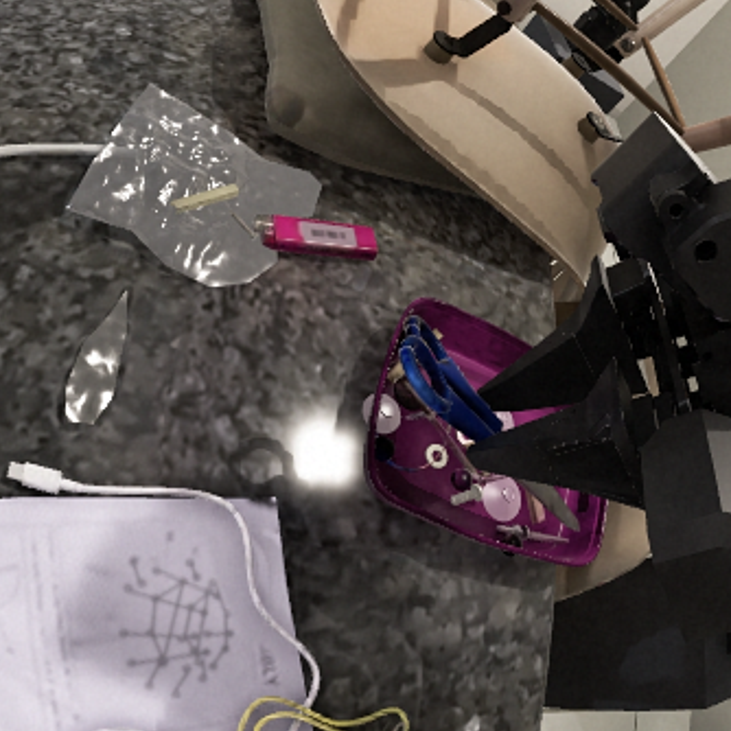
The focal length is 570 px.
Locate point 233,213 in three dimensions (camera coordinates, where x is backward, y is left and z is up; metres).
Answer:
(-0.328, 0.079, 0.091)

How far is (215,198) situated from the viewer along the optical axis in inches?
12.53

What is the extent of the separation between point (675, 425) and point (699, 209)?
0.180 feet

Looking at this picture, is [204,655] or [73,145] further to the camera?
[73,145]

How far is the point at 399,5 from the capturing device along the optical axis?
41.9 centimetres

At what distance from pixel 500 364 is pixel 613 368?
20.5 cm

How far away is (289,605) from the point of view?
0.837 ft

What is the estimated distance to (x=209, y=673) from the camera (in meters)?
0.226

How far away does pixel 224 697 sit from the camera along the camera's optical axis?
224 mm

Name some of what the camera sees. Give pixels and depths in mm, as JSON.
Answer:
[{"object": "pink lighter", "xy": [309, 235], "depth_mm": 339}, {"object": "clear plastic bag", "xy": [114, 184], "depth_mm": 288}]

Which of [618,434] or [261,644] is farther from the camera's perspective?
[261,644]

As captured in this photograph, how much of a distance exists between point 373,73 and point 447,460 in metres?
0.260

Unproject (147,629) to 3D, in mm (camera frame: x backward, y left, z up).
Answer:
(-222, 93, -119)

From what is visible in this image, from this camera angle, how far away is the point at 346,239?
351 mm

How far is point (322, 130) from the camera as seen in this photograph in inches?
14.11

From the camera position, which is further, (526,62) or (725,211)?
(526,62)

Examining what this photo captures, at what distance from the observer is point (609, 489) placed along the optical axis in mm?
191

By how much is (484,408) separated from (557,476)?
45mm
